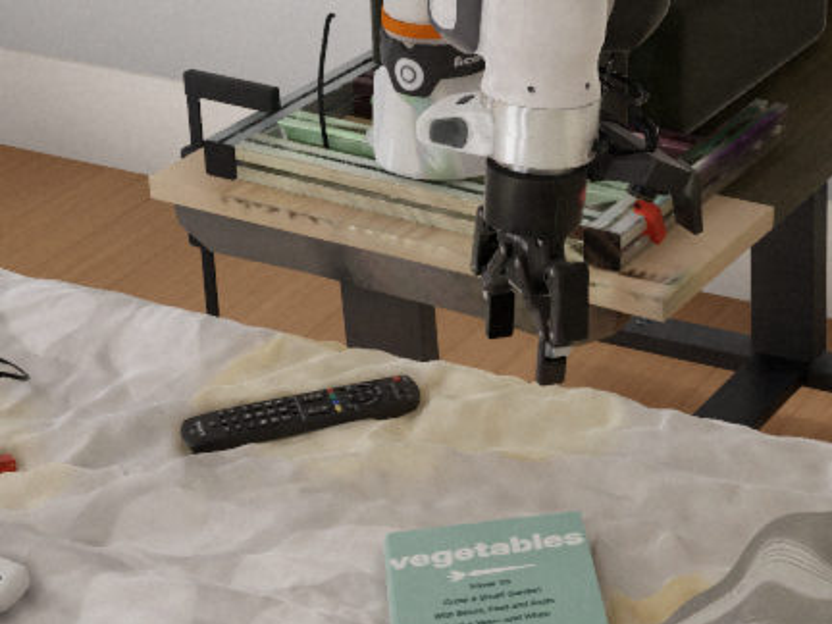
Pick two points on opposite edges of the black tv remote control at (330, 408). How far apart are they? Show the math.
Real span ≈ 21.6 cm
Endpoints: (181, 438), (419, 391)
Apparent span = √((419 - 181)² + (438 - 391)²) = 243 px
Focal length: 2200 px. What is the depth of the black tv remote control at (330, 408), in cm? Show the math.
Distance = focal length · real span / apparent span = 2200 · 21.6 / 243 = 195.6 cm
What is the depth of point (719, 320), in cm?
363.8
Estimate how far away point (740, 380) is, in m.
3.233
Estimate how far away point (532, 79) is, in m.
1.559
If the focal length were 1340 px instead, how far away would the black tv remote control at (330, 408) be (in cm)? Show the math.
Distance = focal length · real span / apparent span = 1340 · 21.6 / 243 = 119.1 cm
